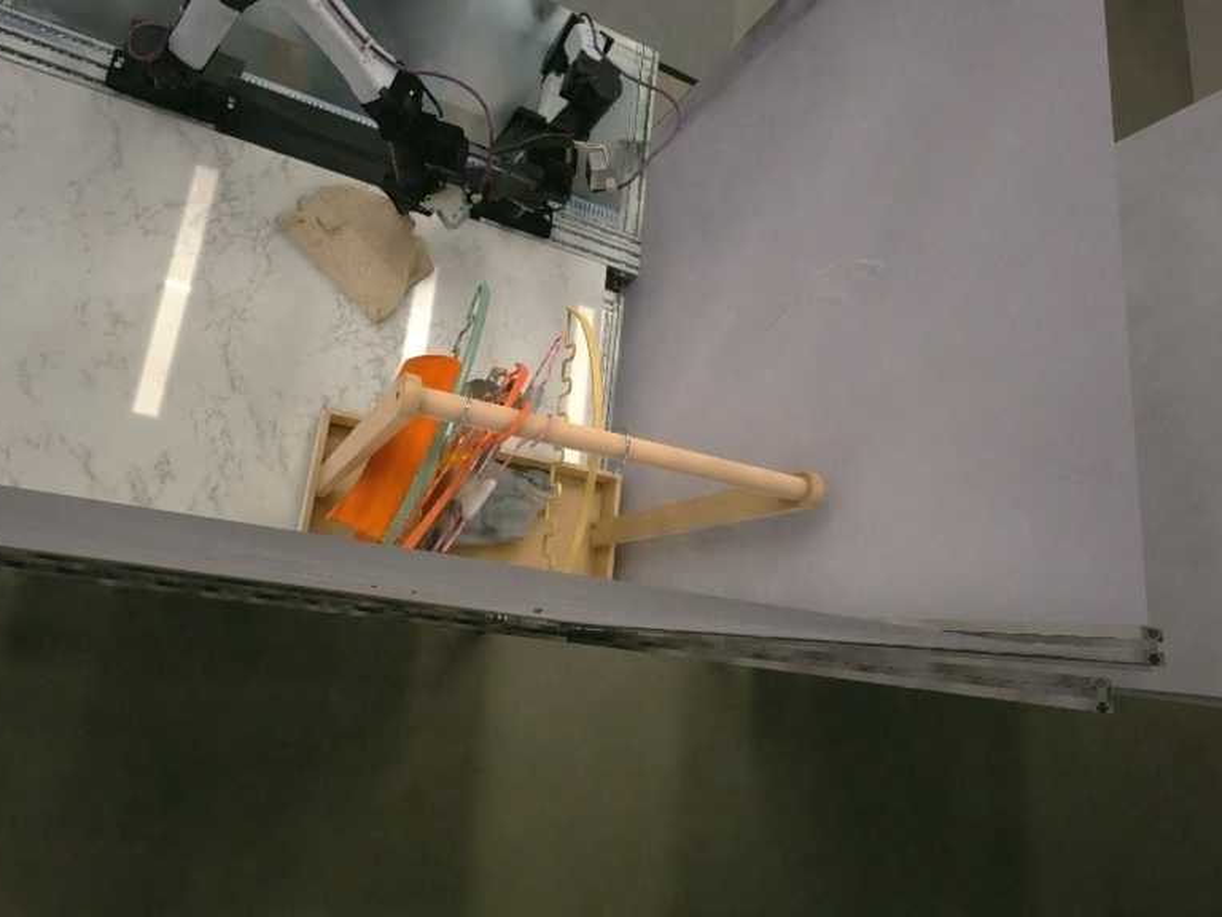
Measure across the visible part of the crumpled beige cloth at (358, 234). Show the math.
True size ~ 23.5 cm
Edges: (316, 192), (412, 288)
Size in the image = sqrt((412 - 316)**2 + (288 - 192)**2) = 136 px
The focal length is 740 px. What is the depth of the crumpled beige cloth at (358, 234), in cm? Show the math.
Depth = focal length * true size / size in the image = 740 * 23.5 / 136 = 127.9 cm
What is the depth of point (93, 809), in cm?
166.0
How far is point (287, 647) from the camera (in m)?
1.88
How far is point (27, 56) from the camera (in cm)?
117.9
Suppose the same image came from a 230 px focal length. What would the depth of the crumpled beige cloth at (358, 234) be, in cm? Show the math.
Depth = focal length * true size / size in the image = 230 * 23.5 / 136 = 39.7 cm
